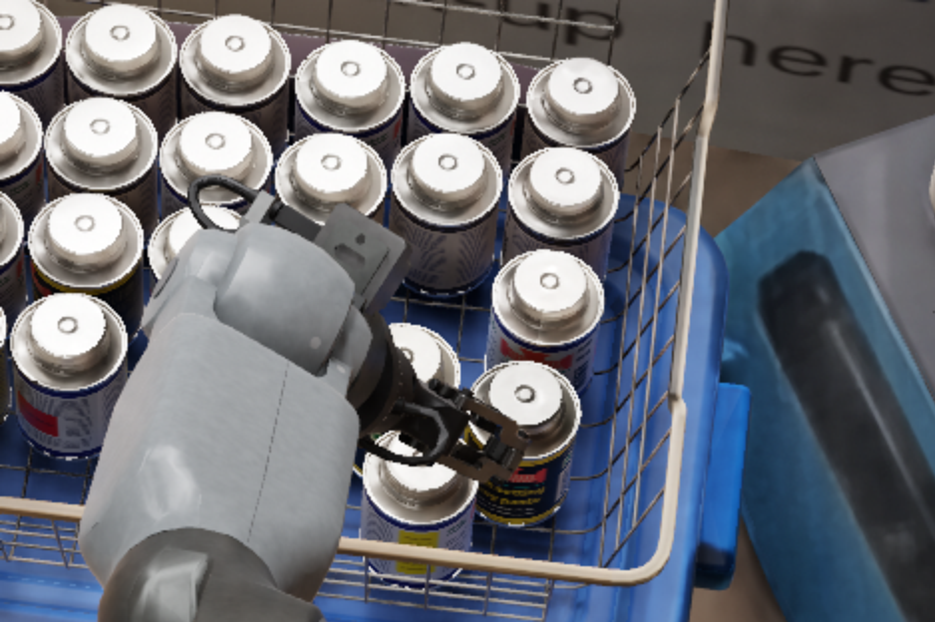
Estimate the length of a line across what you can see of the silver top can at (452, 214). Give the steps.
Real size ≈ 6.5 cm
Edge pixels: (390, 212), (498, 217)
Size in pixels = sqrt((498 - 390)^2 + (217 - 212)^2) = 108 px
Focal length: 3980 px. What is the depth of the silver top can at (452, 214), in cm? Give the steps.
Depth = focal length * real size / size in pixels = 3980 * 6.5 / 108 = 239.5 cm
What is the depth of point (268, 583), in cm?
158.0
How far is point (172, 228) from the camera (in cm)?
232.3
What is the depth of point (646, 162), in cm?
339.8
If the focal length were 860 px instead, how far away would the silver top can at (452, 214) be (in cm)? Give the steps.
Depth = focal length * real size / size in pixels = 860 * 6.5 / 108 = 51.8 cm
